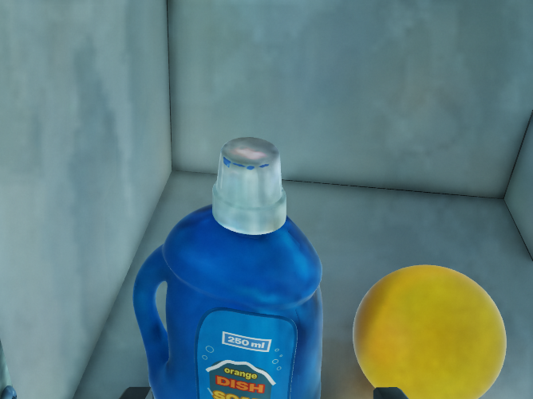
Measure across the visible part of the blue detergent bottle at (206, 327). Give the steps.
Physical span ~ 7.2 cm
Edge pixels: (138, 327), (323, 327)
Span in the image = 323 - 138 = 185 px
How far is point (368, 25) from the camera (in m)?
0.37
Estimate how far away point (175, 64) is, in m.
0.40
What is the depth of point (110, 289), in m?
0.31
